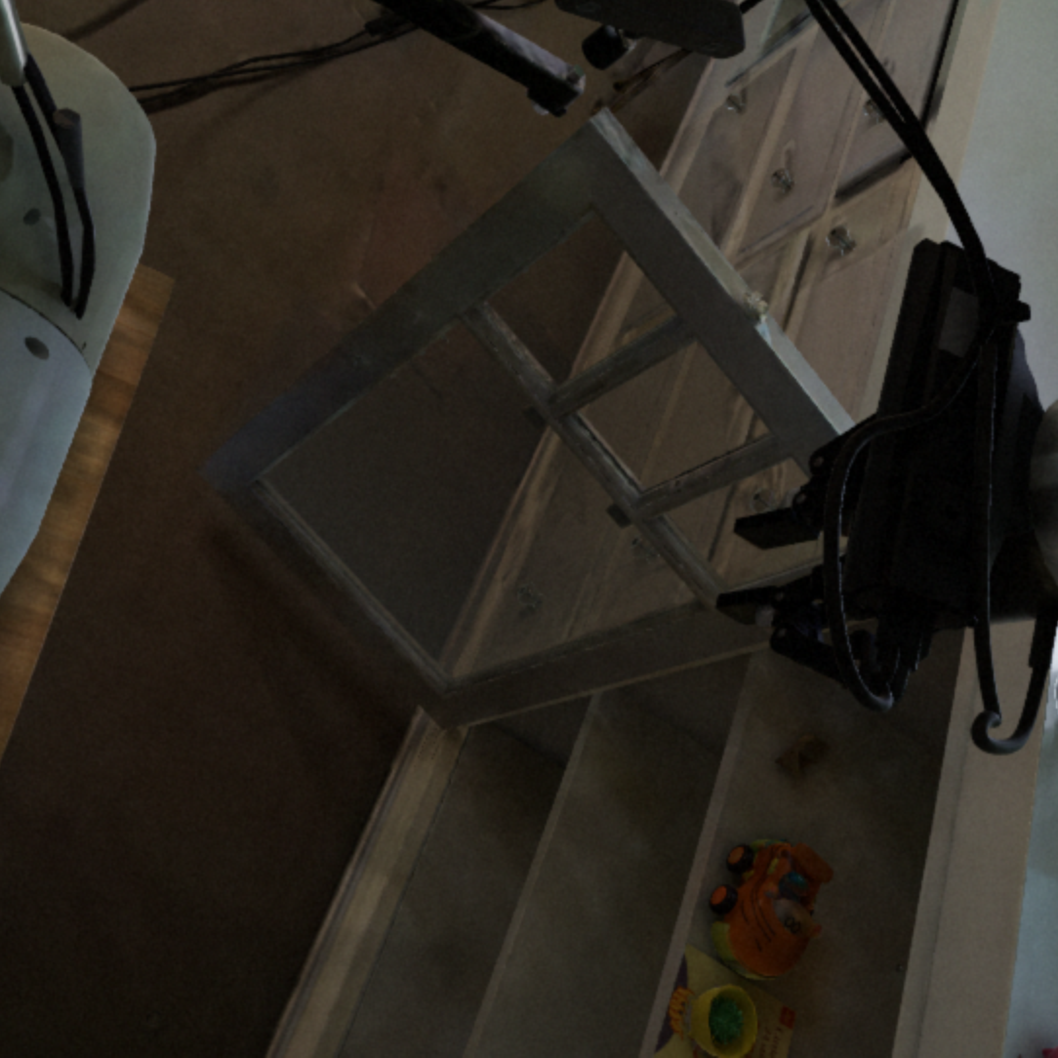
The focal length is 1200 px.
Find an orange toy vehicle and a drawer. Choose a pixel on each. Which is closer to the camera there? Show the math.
Orange toy vehicle: at (785, 922), depth ~ 106.4 cm
Drawer: at (789, 170), depth ~ 186.2 cm
Comparison: 106.4 < 186.2
Closer to the camera: orange toy vehicle
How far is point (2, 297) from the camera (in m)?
0.398
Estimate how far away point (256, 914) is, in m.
1.517
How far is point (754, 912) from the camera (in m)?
1.061
